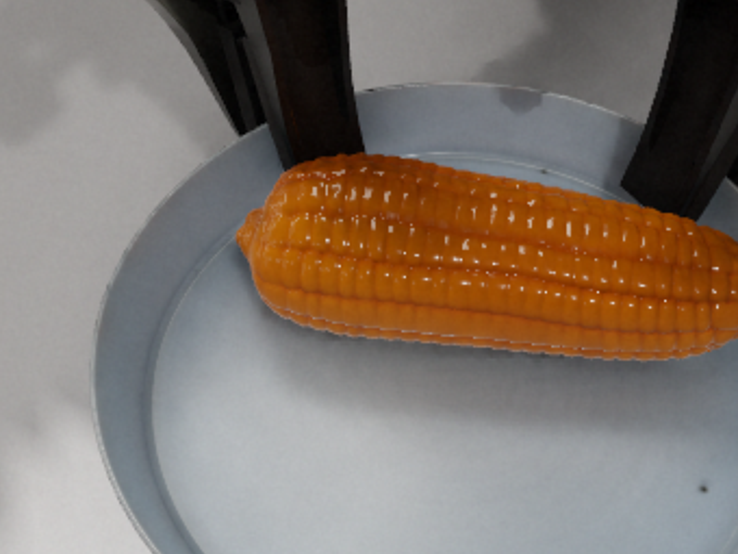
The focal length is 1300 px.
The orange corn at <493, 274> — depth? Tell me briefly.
Depth: 30.8 cm.
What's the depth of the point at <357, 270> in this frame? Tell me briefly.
Close to 30.9 cm.
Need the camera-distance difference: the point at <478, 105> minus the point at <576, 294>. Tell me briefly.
Estimated 6.8 cm.
